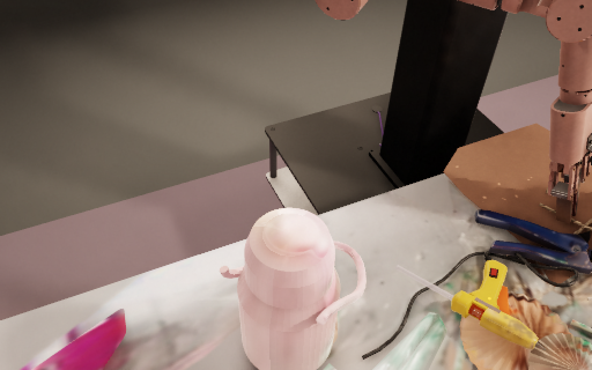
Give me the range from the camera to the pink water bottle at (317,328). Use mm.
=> 561
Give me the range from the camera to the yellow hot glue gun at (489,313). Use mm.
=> 661
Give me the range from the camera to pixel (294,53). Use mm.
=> 2241
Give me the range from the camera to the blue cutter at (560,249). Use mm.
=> 767
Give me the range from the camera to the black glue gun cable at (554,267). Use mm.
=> 744
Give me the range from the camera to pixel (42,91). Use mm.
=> 2018
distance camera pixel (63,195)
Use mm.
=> 1649
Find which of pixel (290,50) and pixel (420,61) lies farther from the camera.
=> pixel (290,50)
